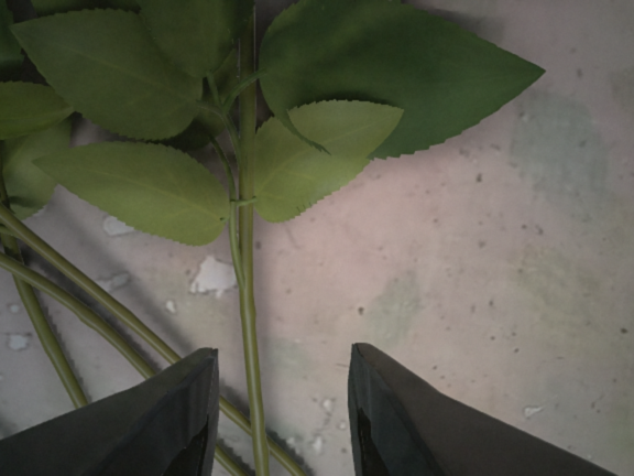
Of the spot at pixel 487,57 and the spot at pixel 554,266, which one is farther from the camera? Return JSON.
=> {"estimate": "spot at pixel 554,266"}
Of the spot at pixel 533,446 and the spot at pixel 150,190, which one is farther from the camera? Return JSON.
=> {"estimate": "spot at pixel 150,190"}
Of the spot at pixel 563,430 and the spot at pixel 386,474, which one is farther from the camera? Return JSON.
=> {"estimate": "spot at pixel 563,430"}
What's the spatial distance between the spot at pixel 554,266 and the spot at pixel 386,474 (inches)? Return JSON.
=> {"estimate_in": 5.2}
